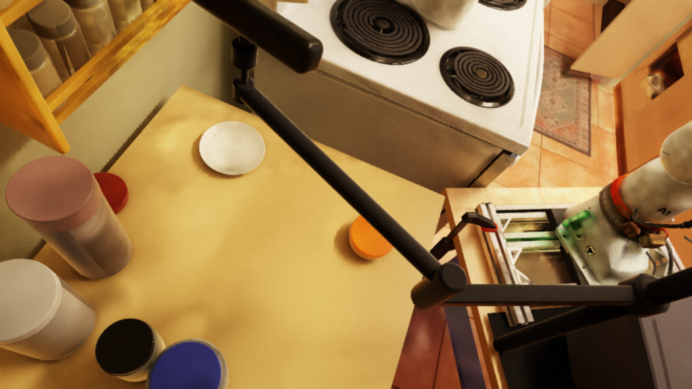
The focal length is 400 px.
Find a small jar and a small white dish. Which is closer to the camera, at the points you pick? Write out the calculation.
Small jar: pixel (134, 344), depth ~ 45.5 cm
Small white dish: pixel (240, 149), depth ~ 70.5 cm
Comparison: 45.5 < 70.5
Closer: small jar
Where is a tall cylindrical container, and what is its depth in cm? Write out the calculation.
Position in the image: (93, 240)
Opposite edges: (48, 243), (100, 186)
Span in the image = sqrt((100 - 48)**2 + (243 - 186)**2) = 77 px
True span ~ 8.8 cm
Distance = focal length * true span / span in the image = 400 * 8.8 / 77 = 45.7 cm
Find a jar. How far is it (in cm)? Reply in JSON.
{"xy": [40, 310], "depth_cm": 40.6}
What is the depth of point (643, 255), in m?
0.848
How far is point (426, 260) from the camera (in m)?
0.410
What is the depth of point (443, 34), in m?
1.004
